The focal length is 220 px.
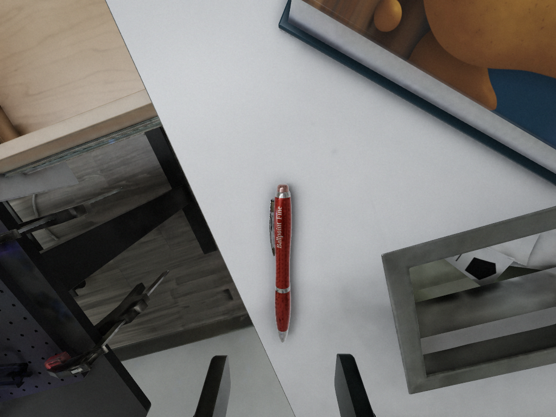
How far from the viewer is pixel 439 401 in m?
0.220

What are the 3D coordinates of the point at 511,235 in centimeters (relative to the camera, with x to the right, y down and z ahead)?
(17.5, 2.0, 16.3)

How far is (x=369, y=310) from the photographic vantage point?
185 mm

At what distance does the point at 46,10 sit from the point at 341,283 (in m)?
0.434

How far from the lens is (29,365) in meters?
0.351

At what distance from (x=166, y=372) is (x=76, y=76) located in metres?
1.293

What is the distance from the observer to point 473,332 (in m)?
0.233

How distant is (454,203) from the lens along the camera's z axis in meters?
0.156

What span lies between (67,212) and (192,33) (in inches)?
14.97

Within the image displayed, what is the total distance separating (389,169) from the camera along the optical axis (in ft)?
0.487

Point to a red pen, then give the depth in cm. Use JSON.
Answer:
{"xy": [283, 284], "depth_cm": 16.2}

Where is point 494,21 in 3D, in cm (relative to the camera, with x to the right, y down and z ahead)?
(8.8, -7.6, 8.8)

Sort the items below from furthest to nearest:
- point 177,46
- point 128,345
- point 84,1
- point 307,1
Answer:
point 128,345 → point 84,1 → point 177,46 → point 307,1

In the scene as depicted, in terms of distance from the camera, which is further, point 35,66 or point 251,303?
point 35,66

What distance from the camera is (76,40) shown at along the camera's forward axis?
0.257 meters

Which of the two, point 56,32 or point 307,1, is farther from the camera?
point 56,32

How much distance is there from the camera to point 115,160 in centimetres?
99.7

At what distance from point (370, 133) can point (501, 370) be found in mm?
261
